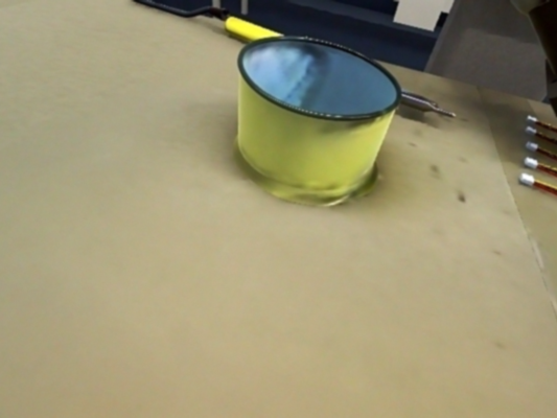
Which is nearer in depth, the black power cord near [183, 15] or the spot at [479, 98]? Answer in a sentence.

Looking at the black power cord near [183, 15] and the spot at [479, 98], what sits nearer the lens is the spot at [479, 98].

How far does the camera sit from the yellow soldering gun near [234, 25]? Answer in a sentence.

The yellow soldering gun near [234, 25] has a depth from the camera of 0.297m.

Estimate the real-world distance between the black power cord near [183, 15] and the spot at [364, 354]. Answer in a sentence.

The 3D distance between the black power cord near [183, 15] and the spot at [364, 354] comes to 0.353m.

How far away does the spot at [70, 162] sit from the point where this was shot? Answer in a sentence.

From where the picture was taken, the spot at [70, 162] is about 0.159m away.

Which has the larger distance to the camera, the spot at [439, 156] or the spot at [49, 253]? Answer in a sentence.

Between the spot at [439, 156] and the spot at [49, 253], the object deeper in the scene is the spot at [439, 156].

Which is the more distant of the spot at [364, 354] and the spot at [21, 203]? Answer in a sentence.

Comparing the spot at [21, 203] and the spot at [364, 354], the more distant object is the spot at [21, 203].

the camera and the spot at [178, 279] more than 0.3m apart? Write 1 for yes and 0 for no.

0

